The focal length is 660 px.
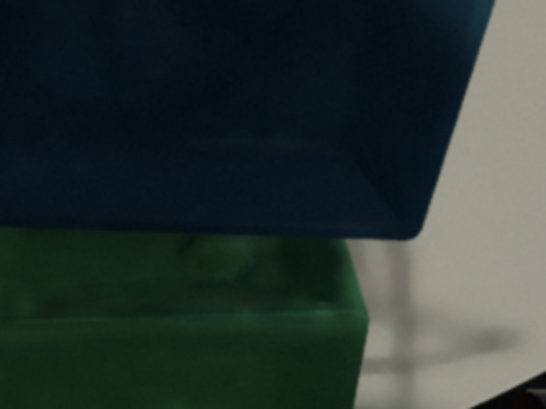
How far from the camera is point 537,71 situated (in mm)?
175

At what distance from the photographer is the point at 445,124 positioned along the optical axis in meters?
0.054

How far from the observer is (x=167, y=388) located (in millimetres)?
75

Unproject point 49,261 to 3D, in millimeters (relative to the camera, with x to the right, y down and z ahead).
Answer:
(-27, 7, 77)

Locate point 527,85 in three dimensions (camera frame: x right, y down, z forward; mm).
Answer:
(64, -30, 177)

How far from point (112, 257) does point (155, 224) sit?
2.3 centimetres

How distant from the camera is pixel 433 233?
0.666 ft

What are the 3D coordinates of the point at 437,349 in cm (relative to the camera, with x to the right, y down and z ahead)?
(5.6, 5.0, 23.4)

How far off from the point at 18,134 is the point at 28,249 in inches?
1.10

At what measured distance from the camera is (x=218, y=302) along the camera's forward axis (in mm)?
70

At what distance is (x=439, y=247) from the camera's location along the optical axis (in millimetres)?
206

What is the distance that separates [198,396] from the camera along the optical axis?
0.251 ft

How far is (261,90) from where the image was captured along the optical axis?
5.5 cm

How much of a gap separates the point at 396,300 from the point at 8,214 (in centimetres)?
17.7

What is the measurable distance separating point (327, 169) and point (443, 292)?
170 millimetres

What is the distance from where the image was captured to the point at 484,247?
0.683 feet

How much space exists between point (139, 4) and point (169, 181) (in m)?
0.015
